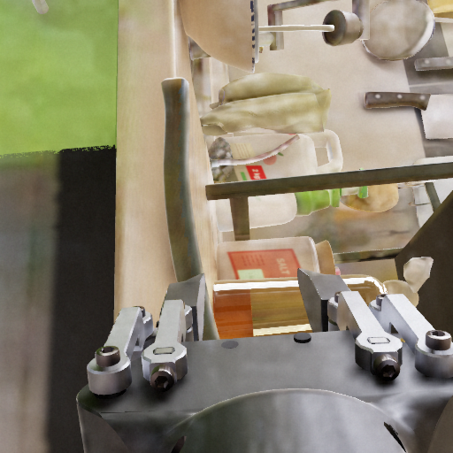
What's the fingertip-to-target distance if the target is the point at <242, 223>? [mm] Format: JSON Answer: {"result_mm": 429}
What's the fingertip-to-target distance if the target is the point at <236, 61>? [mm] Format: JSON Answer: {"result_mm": 279}
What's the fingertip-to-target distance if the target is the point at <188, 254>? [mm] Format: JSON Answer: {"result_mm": 45}
